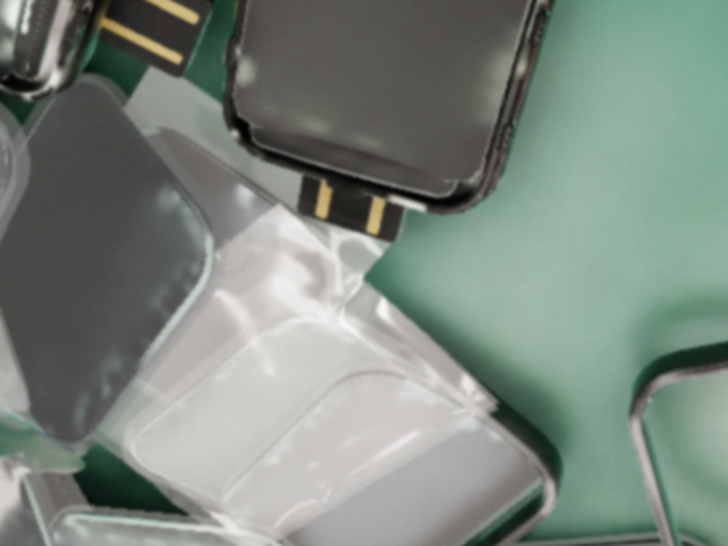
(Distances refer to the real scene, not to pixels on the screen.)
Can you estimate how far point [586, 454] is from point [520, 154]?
~4.8 cm
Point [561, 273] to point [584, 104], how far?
~2.5 cm
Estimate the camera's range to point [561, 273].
~17.5 cm
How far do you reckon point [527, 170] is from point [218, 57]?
~4.0 cm
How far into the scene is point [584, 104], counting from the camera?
~16.1 cm
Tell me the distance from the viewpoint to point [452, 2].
~14.4 cm
